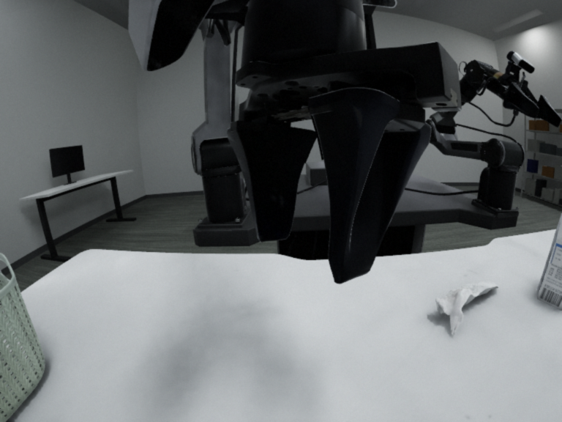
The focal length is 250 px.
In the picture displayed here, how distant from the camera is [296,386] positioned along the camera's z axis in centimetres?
14.9

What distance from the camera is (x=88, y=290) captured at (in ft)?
0.85

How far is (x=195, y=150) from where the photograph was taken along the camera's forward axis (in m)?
0.39

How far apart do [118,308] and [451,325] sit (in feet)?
1.15

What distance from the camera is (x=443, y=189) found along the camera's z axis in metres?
0.65

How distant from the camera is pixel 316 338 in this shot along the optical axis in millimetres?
197

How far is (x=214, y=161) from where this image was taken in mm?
411

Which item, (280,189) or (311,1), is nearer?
(311,1)

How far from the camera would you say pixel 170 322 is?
8.59 inches

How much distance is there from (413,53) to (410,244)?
0.65 meters

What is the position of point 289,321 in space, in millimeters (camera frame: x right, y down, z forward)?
(8, 105, 222)

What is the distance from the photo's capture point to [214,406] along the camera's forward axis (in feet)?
0.43

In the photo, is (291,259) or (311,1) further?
(291,259)

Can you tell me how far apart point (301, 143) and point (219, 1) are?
0.10 metres

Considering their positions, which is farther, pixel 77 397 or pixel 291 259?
pixel 291 259

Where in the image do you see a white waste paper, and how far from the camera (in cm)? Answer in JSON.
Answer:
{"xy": [467, 293], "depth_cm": 17.6}

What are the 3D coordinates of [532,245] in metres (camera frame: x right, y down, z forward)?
(0.460, 0.062, 0.286)

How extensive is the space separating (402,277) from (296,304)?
5.45 inches
